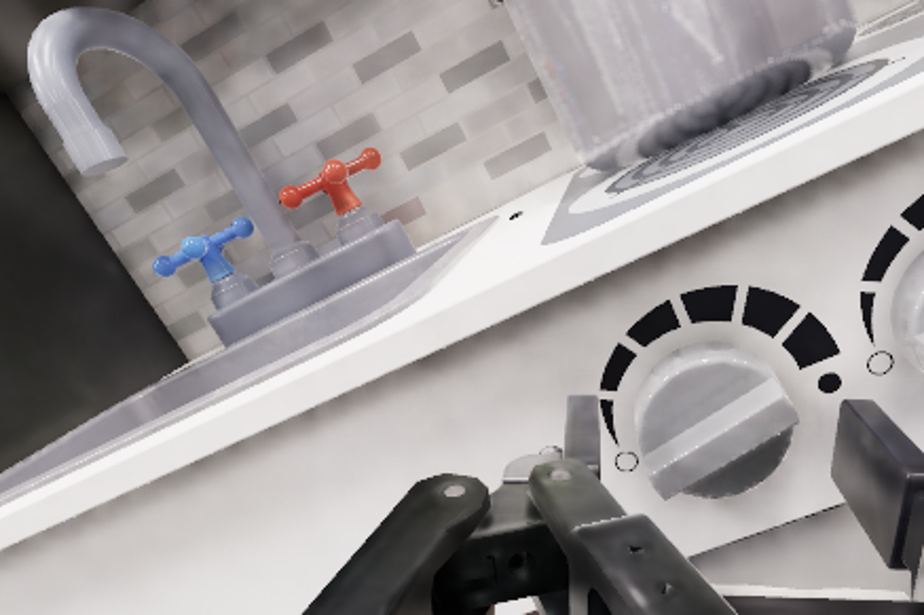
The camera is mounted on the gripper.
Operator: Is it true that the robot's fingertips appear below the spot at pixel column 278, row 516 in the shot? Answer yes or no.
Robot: No.
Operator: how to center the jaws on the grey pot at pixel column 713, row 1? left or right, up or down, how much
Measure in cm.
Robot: right 0.5 and up 10.5
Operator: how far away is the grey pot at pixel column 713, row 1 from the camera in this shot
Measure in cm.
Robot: 21.3
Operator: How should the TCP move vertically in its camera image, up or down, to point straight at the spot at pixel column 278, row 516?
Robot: down
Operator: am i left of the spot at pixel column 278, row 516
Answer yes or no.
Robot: No.
